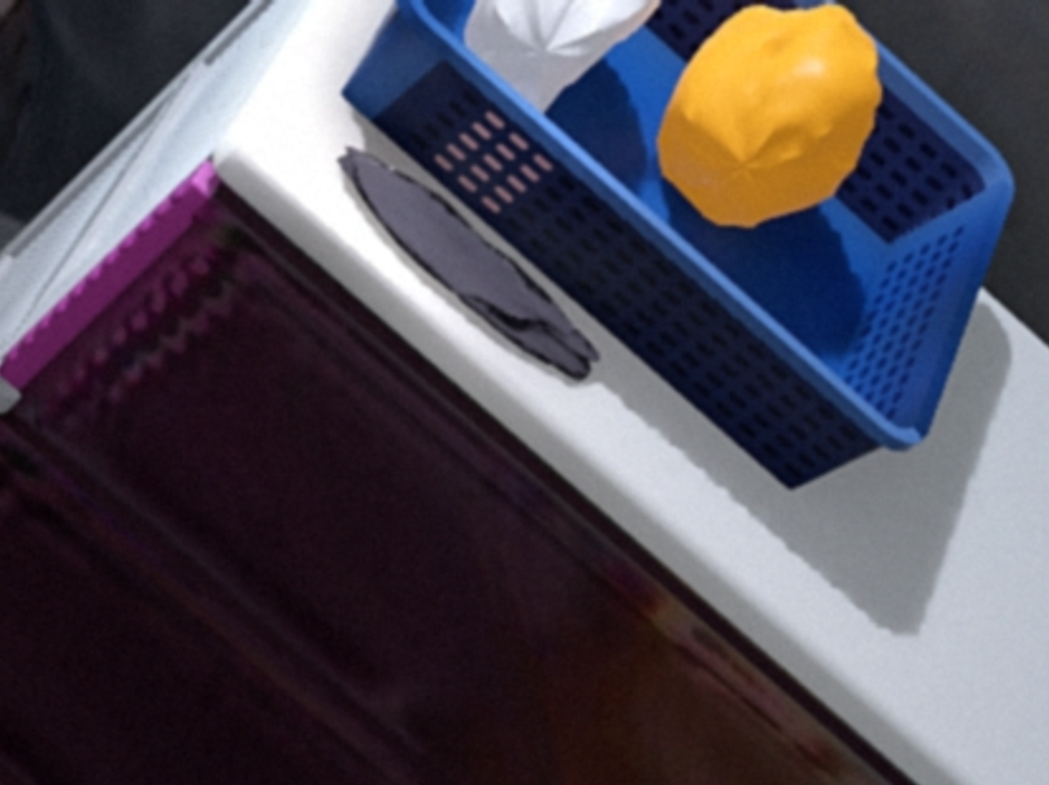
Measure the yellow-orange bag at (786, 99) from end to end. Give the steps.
Real size ≈ 13.7 cm
Opposite edges: (687, 199), (858, 28)
Size in pixels = √((858 − 687)² + (199 − 28)²) = 242 px
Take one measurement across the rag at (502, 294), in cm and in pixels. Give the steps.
Real size ≈ 17.5 cm
Opposite edges: (344, 154), (590, 372)
Size in pixels = √((590 − 344)² + (372 − 154)²) = 329 px
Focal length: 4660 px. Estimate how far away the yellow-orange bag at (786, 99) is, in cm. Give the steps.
Depth = focal length × real size / size in pixels = 4660 × 13.7 / 242 = 263.8 cm
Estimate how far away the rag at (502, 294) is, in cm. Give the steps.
Depth = focal length × real size / size in pixels = 4660 × 17.5 / 329 = 247.9 cm
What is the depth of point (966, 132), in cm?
267.9
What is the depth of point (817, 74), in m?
2.526
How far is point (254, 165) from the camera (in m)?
2.395
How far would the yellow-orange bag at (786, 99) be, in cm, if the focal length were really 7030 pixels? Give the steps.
Depth = focal length × real size / size in pixels = 7030 × 13.7 / 242 = 398.0 cm
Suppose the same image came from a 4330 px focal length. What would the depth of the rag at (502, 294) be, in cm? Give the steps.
Depth = focal length × real size / size in pixels = 4330 × 17.5 / 329 = 230.3 cm
